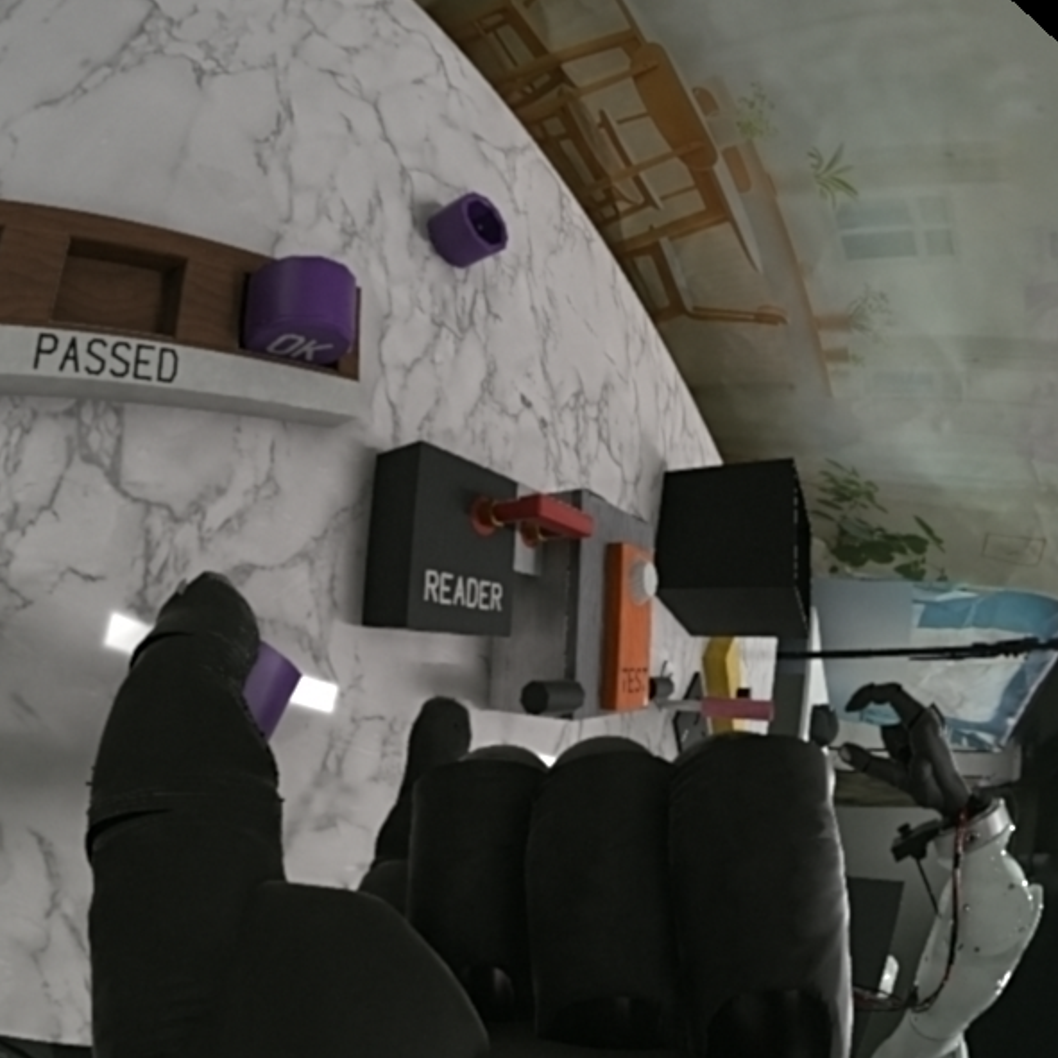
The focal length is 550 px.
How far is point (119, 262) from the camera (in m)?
0.143
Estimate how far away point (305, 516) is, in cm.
23.1
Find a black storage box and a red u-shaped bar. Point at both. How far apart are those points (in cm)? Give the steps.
Black storage box: pixel (758, 557), depth ≈ 46.3 cm
Red u-shaped bar: pixel (543, 518), depth ≈ 25.2 cm
Offset across the image ≈ 21.7 cm
Depth offset = 46.3 − 25.2 = 21.1 cm
Straight-line distance = √(offset across the image² + depth offset²) = √(21.7² + 21.1²) = 30.3 cm
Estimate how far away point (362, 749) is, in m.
0.255
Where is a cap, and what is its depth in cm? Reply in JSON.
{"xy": [294, 305], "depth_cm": 16.9}
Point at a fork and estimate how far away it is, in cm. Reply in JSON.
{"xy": [759, 715], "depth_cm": 46.6}
